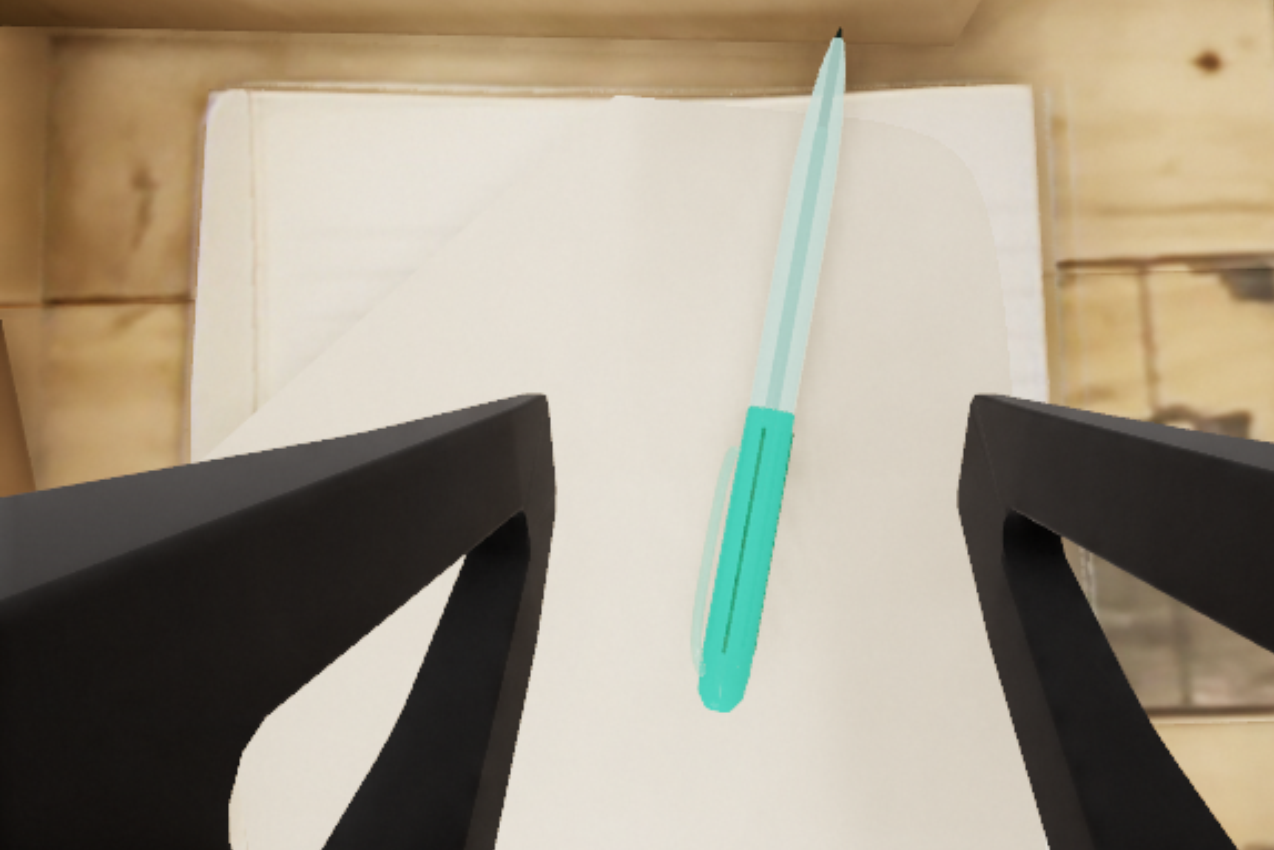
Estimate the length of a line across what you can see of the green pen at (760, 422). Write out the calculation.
Actual size ≈ 14.1 cm
Edges: (709, 709), (826, 53)
Apparent size = sqrt((826 - 709)^2 + (709 - 53)^2) = 666 px
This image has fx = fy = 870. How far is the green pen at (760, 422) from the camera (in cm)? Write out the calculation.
Distance from the camera = focal length * actual size / apparent size = 870 * 14.1 / 666 = 18.4 cm
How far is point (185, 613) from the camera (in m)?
0.033
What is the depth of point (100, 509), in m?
0.037
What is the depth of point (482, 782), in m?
0.071
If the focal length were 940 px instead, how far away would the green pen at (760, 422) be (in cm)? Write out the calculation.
Distance from the camera = focal length * actual size / apparent size = 940 * 14.1 / 666 = 19.9 cm
